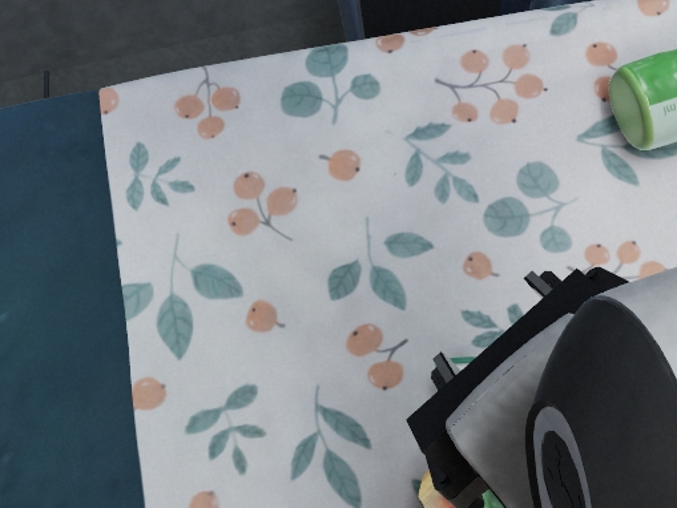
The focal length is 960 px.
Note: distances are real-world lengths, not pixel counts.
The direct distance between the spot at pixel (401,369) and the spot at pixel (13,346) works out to 289 millimetres.
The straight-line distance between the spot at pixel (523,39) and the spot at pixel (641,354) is 566 millimetres.
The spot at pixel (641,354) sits 223 millimetres from the camera.
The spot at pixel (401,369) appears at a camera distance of 696 millimetres.
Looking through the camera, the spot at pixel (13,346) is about 729 millimetres away.
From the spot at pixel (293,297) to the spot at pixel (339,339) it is 48 millimetres.
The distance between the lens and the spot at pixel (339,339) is 705 millimetres.
